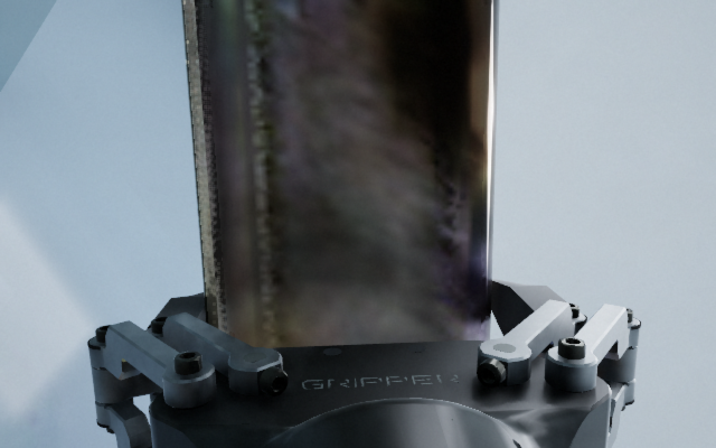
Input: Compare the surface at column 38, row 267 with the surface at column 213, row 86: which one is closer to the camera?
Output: the surface at column 213, row 86
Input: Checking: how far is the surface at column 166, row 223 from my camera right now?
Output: roughly 117.5cm
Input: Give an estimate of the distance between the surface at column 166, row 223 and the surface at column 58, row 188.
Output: roughly 20.8cm
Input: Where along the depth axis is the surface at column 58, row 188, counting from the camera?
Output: roughly 103.5cm
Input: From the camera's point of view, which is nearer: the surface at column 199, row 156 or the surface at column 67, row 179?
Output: the surface at column 199, row 156
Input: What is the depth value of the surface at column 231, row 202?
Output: roughly 18.2cm
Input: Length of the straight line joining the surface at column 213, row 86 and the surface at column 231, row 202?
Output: roughly 3.5cm
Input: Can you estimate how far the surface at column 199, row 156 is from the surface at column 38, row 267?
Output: roughly 86.8cm
